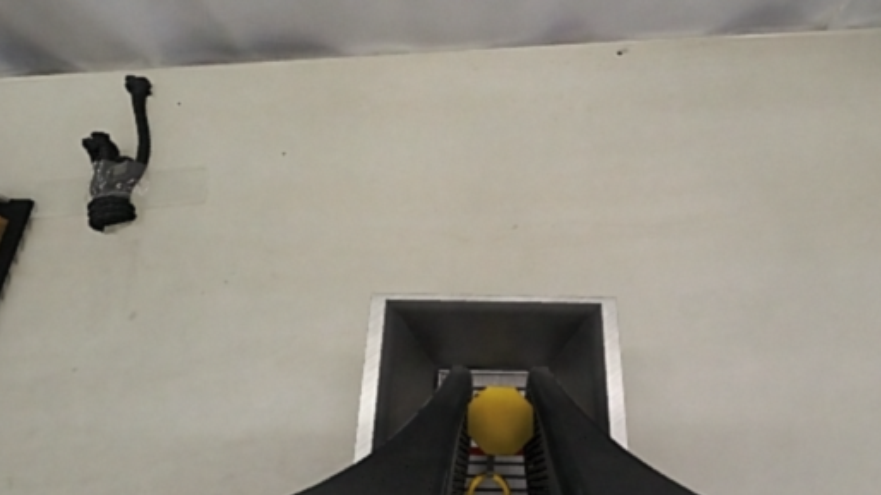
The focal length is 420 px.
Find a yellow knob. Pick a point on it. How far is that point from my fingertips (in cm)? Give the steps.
Where the fingertips would meet: pixel (498, 399), depth ≈ 12.0 cm
Yellow knob: pixel (487, 417), depth ≈ 9.5 cm
Ahead = object depth - fingertip depth = 9.5 - 12.0 = -2.5 cm
Right of the fingertips ≈ -0.3 cm
Down from the fingertips ≈ -0.1 cm
Distance = √(ahead² + right² + down²) = √((-2.5)² + (-0.3)² + (-0.1)²) = 2.5 cm
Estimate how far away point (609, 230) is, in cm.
29.5
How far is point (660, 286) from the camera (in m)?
0.282
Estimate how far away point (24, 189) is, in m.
0.304
